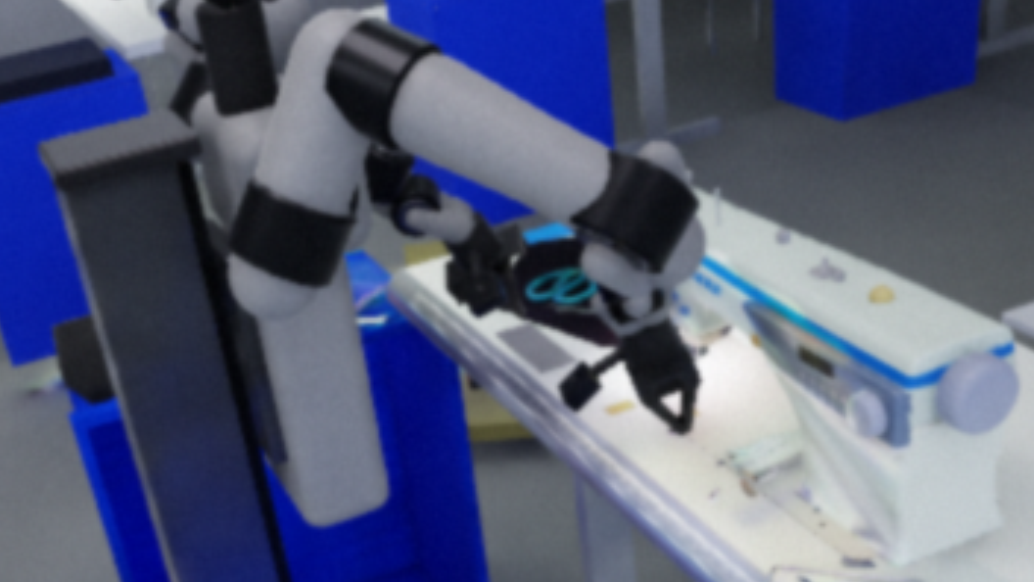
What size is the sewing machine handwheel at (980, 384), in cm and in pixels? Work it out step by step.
Actual size ≈ 7.2 cm
Opposite edges: (957, 431), (995, 356)
Size in pixels = sqrt((995 - 957)^2 + (431 - 356)^2) = 84 px
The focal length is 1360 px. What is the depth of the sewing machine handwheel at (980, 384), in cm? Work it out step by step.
Depth = focal length * actual size / size in pixels = 1360 * 7.2 / 84 = 116.6 cm
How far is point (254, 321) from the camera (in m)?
1.256
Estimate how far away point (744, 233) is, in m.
1.454
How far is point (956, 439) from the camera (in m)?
1.234
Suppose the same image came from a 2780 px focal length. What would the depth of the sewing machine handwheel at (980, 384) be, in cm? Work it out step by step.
Depth = focal length * actual size / size in pixels = 2780 * 7.2 / 84 = 238.3 cm
